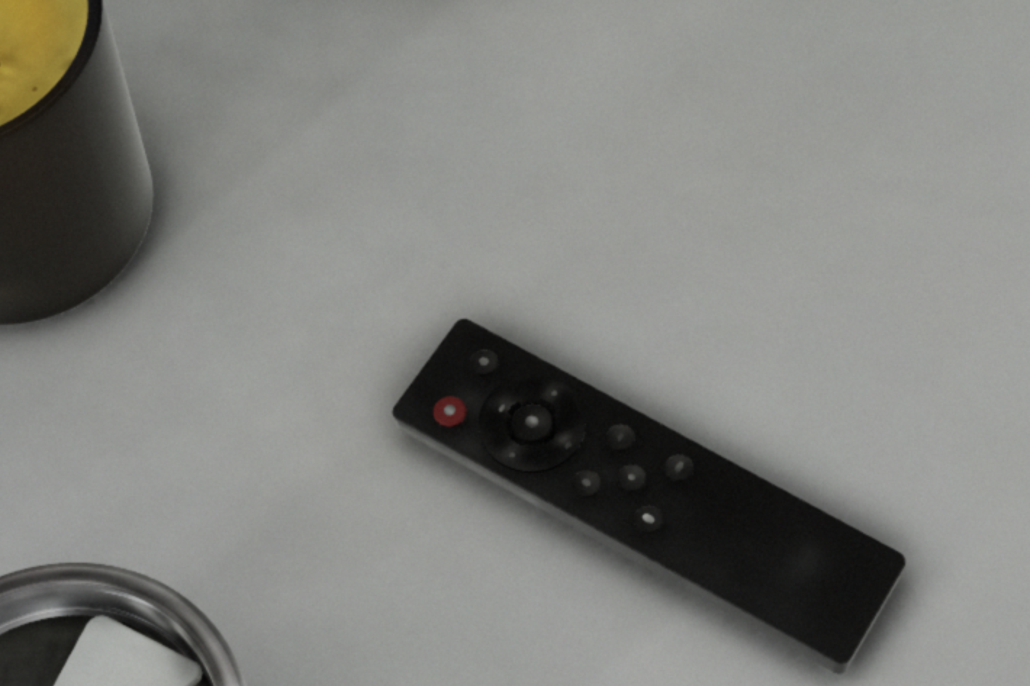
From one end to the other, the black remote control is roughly 0.152 m.
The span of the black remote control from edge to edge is 0.039 m.
